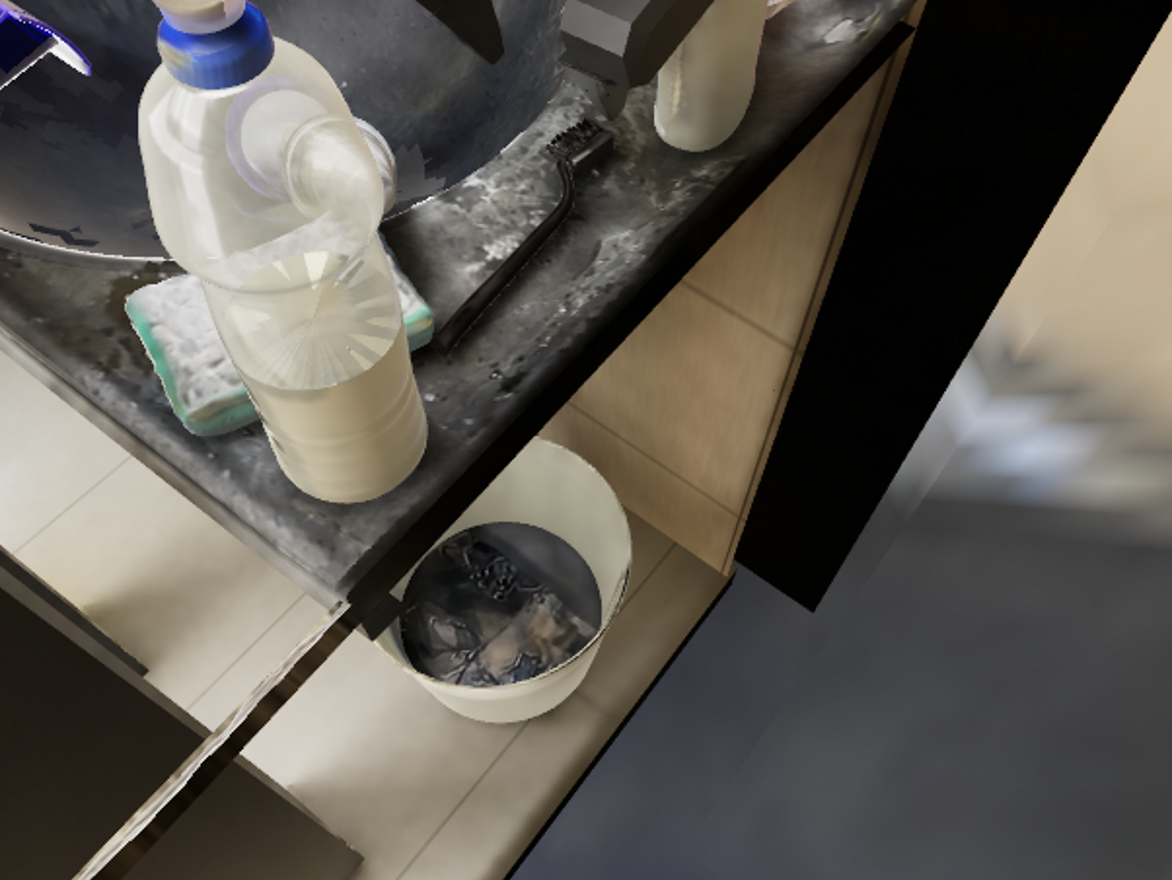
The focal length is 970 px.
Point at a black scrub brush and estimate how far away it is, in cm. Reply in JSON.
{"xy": [592, 146], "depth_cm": 52.6}
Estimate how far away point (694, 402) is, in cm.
108.1
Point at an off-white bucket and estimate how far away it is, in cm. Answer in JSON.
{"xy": [579, 514], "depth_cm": 122.0}
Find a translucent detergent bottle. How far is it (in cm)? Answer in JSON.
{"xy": [265, 211], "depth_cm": 27.6}
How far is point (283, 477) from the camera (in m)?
0.434
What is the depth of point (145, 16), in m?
0.747
